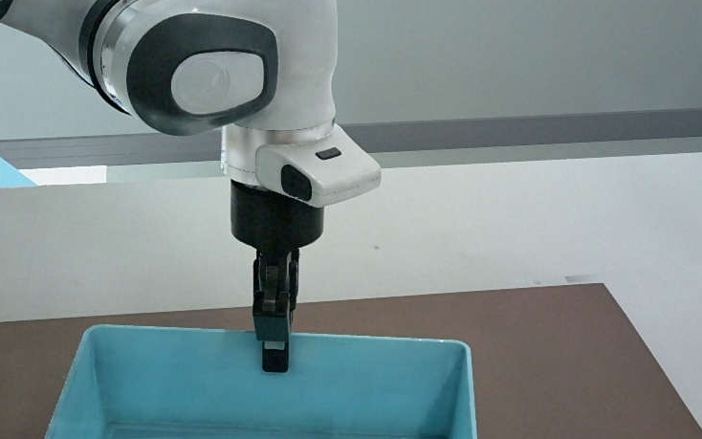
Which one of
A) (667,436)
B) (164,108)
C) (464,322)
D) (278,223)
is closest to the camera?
(164,108)

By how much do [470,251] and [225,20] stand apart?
0.68 metres

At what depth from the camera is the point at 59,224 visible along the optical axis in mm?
1462

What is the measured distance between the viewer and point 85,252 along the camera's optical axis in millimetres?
1407

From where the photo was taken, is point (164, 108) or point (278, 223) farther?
point (278, 223)

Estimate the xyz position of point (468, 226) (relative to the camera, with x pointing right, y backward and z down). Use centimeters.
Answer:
(14.6, -148.6, 0.8)

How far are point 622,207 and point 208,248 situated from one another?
53.7cm

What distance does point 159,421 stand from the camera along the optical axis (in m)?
1.04

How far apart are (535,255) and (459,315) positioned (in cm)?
16.6

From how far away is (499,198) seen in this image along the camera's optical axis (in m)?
1.55

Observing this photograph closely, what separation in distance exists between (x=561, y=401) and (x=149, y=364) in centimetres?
42.0

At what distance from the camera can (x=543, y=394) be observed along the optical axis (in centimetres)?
119.3

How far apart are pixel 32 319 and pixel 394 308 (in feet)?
1.29

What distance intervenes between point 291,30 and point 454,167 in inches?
31.47

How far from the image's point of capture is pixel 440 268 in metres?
1.40

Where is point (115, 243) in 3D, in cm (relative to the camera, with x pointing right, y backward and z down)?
(-28.2, -142.6, 2.9)

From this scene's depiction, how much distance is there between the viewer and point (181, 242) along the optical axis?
1432 mm

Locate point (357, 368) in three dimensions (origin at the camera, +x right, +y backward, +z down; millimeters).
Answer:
(5, -1008, 126)

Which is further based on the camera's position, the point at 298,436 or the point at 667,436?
the point at 667,436

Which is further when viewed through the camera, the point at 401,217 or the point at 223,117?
the point at 401,217

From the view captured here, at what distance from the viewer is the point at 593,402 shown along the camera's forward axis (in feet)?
3.89

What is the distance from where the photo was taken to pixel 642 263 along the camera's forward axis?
141.9 centimetres

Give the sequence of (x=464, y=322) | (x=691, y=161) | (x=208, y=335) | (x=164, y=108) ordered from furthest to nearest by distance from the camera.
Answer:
(x=691, y=161), (x=464, y=322), (x=208, y=335), (x=164, y=108)
